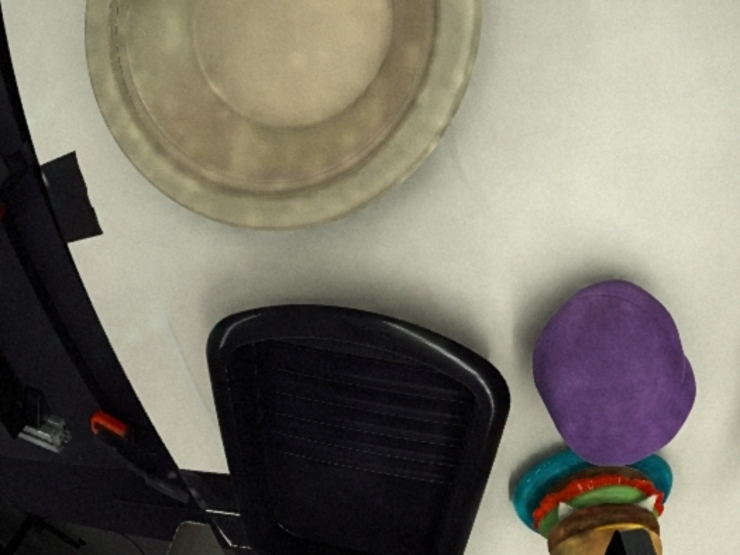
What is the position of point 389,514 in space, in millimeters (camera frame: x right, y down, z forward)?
(11, 162, 326)

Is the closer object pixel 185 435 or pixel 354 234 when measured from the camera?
pixel 354 234

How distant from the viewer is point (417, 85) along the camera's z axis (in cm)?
16.6

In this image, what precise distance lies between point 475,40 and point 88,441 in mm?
473

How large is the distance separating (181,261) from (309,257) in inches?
2.93

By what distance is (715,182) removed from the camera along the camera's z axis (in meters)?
0.184

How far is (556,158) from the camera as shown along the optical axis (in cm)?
19.8

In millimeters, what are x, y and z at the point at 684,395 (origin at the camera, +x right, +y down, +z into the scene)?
(131, 49, 183)

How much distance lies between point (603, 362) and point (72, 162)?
0.282 metres

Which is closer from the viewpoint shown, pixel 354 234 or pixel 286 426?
pixel 354 234

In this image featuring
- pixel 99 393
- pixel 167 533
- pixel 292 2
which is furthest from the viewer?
pixel 167 533

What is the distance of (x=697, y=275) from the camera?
0.673 feet

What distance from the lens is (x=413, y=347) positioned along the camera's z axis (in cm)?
21.9

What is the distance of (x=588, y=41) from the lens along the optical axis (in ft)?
0.566

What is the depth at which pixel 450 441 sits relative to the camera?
0.279 m

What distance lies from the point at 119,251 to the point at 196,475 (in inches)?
7.26

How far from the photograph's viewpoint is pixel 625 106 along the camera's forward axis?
180mm
